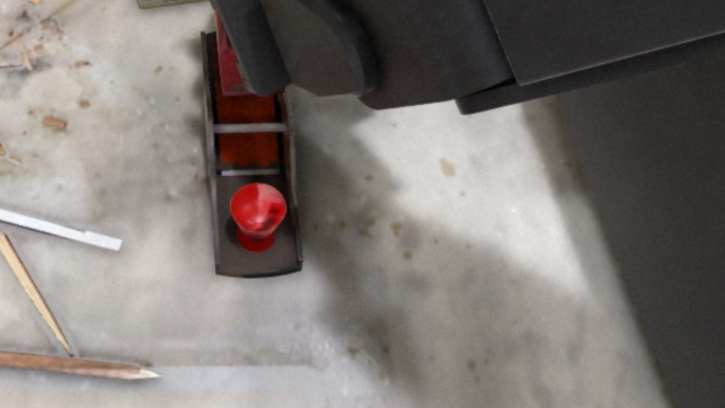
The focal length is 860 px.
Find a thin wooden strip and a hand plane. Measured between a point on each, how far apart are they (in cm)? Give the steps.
Thin wooden strip: pixel (33, 290), depth ≈ 46.1 cm
Hand plane: pixel (253, 238), depth ≈ 47.4 cm
Offset across the image ≈ 12.0 cm
Depth offset = 47.4 - 46.1 = 1.3 cm
Straight-line distance = sqrt(offset across the image^2 + depth offset^2) = sqrt(12.0^2 + 1.3^2) = 12.1 cm
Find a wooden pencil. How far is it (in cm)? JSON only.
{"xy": [132, 373], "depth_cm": 43.9}
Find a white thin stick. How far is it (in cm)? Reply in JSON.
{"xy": [109, 245], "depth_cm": 47.9}
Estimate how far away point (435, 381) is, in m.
0.46
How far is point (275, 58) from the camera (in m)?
0.42
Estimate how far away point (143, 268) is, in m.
0.48
